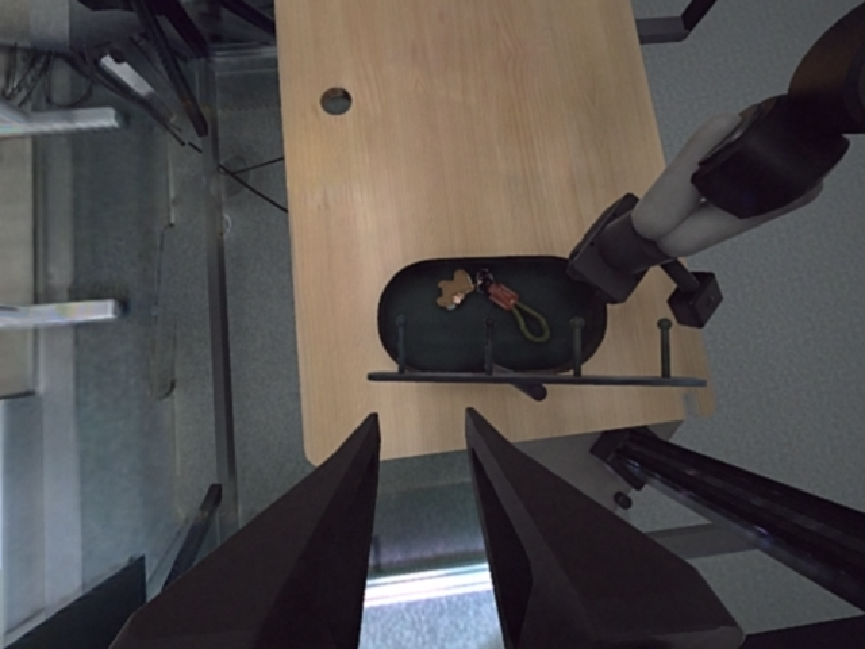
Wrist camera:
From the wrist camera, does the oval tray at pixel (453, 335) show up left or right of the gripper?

The answer is right.

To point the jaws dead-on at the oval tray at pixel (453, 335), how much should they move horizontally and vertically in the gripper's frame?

Shift 1.9 in to the right and 3.5 in down.

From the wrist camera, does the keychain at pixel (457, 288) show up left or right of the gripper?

The answer is right.

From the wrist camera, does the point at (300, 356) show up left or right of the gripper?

The answer is left.

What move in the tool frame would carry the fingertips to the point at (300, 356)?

Measured from the fingertips in the gripper's own frame, the point at (300, 356) lies 6.7 in to the left, 4.8 in down and 10.5 in forward.

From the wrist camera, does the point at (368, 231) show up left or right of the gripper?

The answer is left.

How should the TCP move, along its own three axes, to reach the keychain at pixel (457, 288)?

The TCP reaches the keychain at pixel (457, 288) after a tool-frame translation of 2.1 in to the right, 1.1 in down and 11.0 in forward.

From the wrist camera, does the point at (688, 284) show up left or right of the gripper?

The answer is right.

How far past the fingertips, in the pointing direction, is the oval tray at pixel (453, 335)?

Roughly 10.1 in ahead of the tips.

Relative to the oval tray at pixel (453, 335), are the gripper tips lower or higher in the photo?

In the photo, the gripper tips appear lower than the oval tray at pixel (453, 335).

